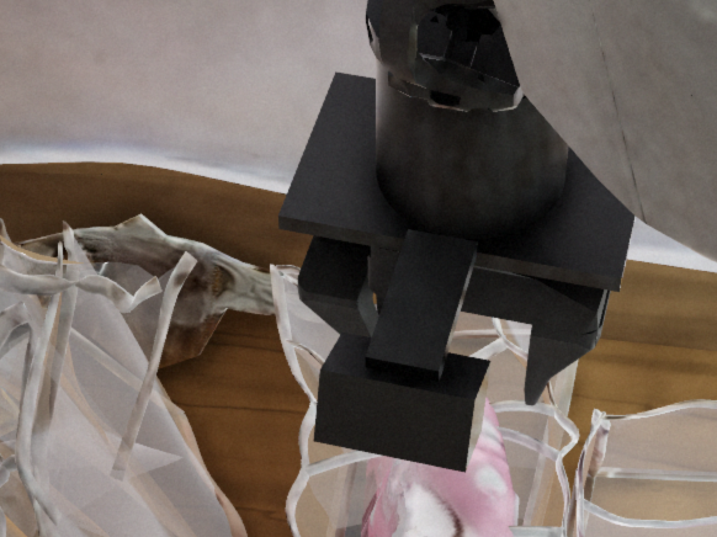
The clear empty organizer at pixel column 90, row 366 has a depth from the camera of 70.9 centimetres.
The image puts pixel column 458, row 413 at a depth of 48.0 centimetres.
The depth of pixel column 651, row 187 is 39.3 centimetres.
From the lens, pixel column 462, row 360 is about 49.8 centimetres away.
